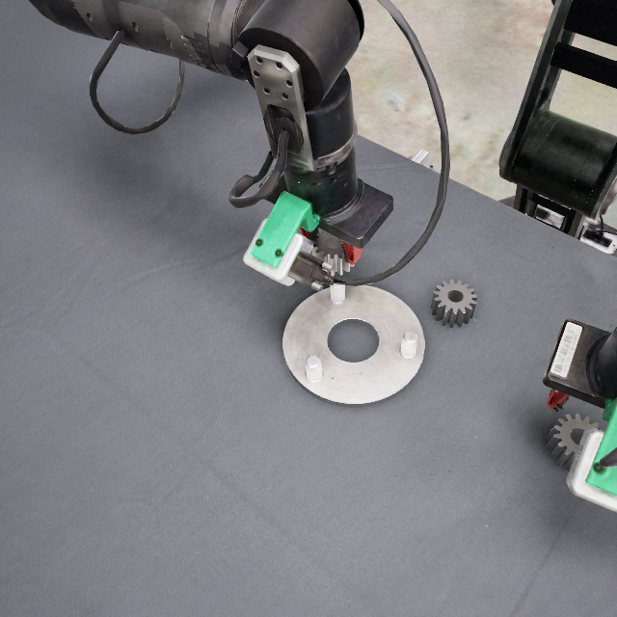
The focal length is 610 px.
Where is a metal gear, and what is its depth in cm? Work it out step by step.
Position in the image: (445, 299)
Opposite edges: (432, 298), (475, 308)
Size in the image = sqrt((475 - 432)**2 + (308 - 298)**2) = 44 px
True size ~ 4.2 cm
Depth = focal length * true size / size in the image = 610 * 4.2 / 44 = 58.2 cm
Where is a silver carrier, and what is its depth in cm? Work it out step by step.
Position in the image: (389, 364)
Opposite edges: (282, 342), (424, 350)
Size in the image = sqrt((424 - 282)**2 + (350 - 342)**2) = 142 px
True size ~ 13.6 cm
Depth = focal length * true size / size in the image = 610 * 13.6 / 142 = 58.4 cm
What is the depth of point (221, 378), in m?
0.58
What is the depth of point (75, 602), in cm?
47.2
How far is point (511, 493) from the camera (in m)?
0.51
